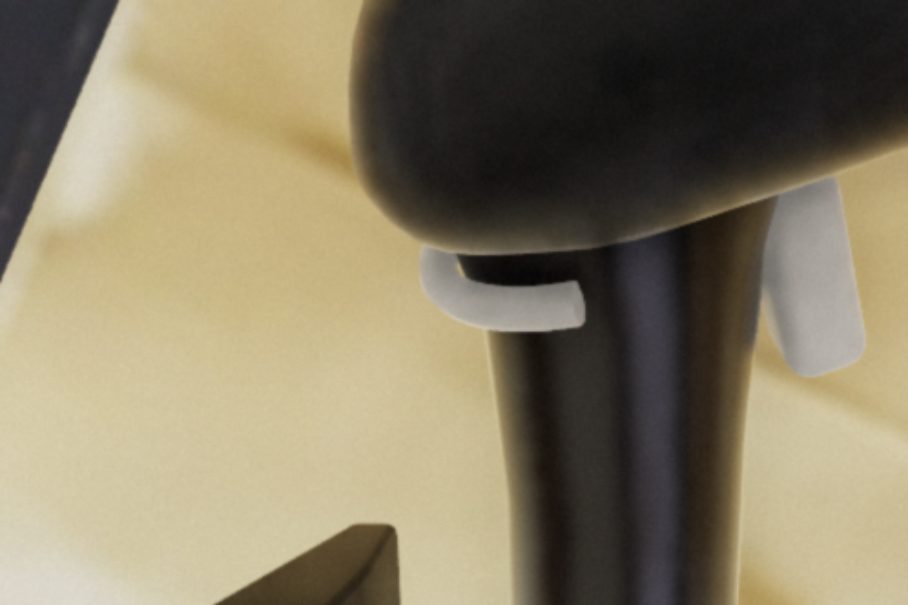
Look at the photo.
In the direction the fingers point, how far is the spot at (515,301) ahead of the jaws? Answer: Roughly 0.009 m ahead of the tips.
Should the hand be moved left or right to match up with the spot at (515,301)? Answer: The spot at (515,301)? left.
how far in front of the tool tip is the spot at (526,458), along the approach Answer: 0.023 m or so.
